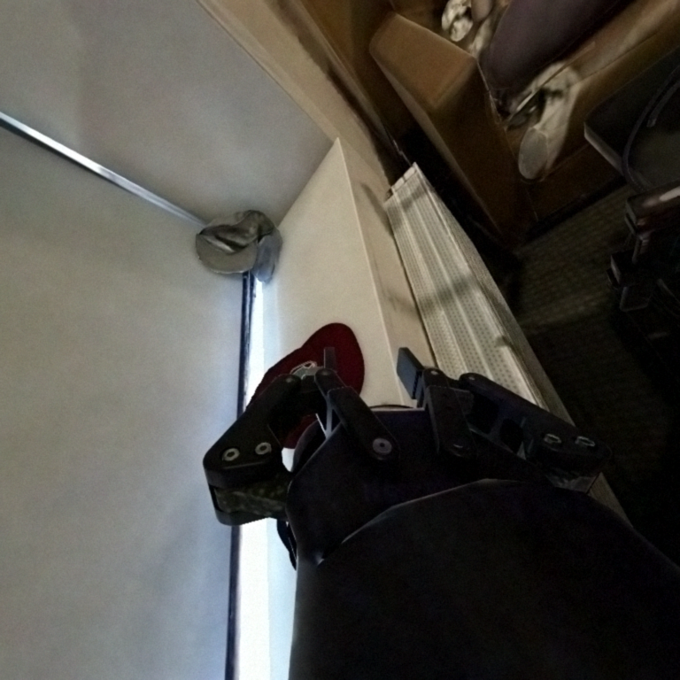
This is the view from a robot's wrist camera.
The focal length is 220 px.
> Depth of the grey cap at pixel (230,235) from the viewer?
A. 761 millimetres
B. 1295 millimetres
A.
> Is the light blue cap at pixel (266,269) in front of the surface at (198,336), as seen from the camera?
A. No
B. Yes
A.
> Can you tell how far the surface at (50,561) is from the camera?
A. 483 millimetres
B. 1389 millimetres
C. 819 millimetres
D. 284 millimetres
D.
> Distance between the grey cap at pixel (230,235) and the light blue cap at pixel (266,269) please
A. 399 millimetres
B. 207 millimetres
B.
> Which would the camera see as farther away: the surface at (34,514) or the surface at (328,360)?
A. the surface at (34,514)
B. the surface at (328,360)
A.
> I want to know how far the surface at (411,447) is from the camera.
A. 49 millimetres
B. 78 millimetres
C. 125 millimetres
B.
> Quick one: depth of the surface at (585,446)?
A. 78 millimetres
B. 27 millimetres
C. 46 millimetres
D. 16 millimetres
A.
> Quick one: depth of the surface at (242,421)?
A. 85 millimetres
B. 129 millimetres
A.
